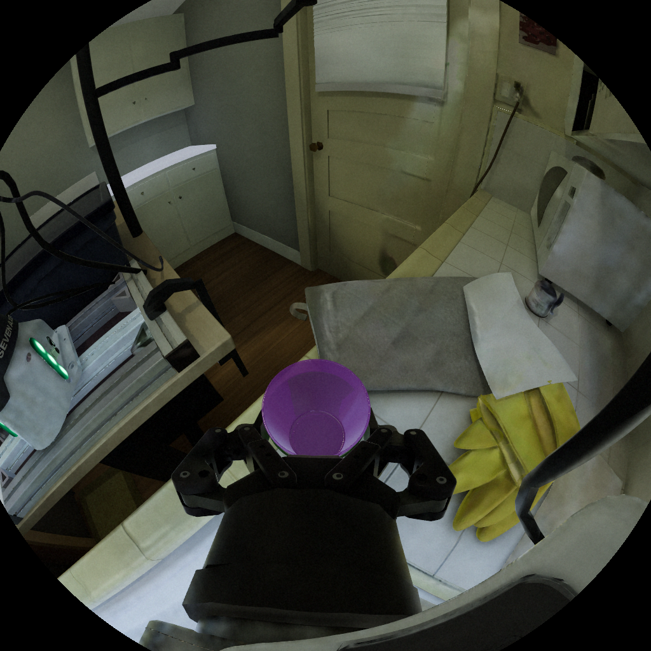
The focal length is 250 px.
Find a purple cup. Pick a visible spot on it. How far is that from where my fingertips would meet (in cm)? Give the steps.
Where the fingertips would meet: at (317, 413), depth ~ 20.5 cm
Purple cup: at (322, 391), depth ~ 22.4 cm
Forward = object depth - fingertip depth = 22.4 - 20.5 = 1.9 cm
Right of the fingertips ~ 0.4 cm
Down from the fingertips ~ -1.4 cm
Distance = sqrt(forward**2 + right**2 + down**2) = sqrt(1.9**2 + 0.4**2 + (-1.4)**2) = 2.4 cm
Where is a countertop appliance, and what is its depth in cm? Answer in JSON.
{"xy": [580, 227], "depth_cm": 27.8}
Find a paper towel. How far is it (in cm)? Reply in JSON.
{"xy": [517, 361], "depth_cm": 23.7}
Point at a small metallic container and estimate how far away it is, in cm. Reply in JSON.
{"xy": [547, 301], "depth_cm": 31.7}
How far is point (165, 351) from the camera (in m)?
0.266
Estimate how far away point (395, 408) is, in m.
0.269
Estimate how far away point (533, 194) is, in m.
0.602
